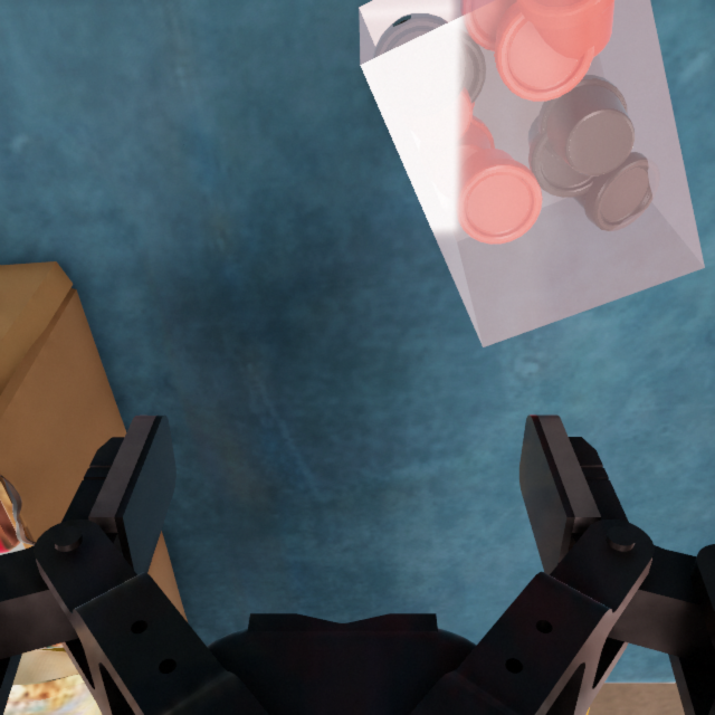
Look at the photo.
[INFO] the surface at (713, 210) depth from viewpoint: 33 cm
[INFO] the translucent box seen at (530, 123) z-depth: 22 cm
[INFO] camera-to-surface at (350, 236) distance: 33 cm
[INFO] the surface at (99, 366) distance to camera: 37 cm
[INFO] est. distance the surface at (713, 210) to the translucent box seen at (530, 123): 15 cm
